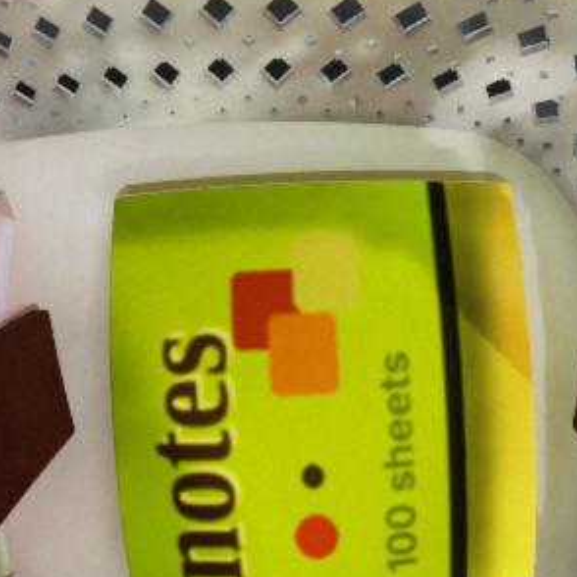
### The surface at 360,576 — depth?
7.2 cm

### So how far away from us is the surface at 258,483 in this picture?
7.6 cm

### Could you figure out which of the surface at 218,142 and the surface at 395,0 is farther away?
the surface at 218,142

### Estimate depth: the surface at 203,566.
7.3 cm

### Camera distance of the surface at 320,475?
7.6 cm

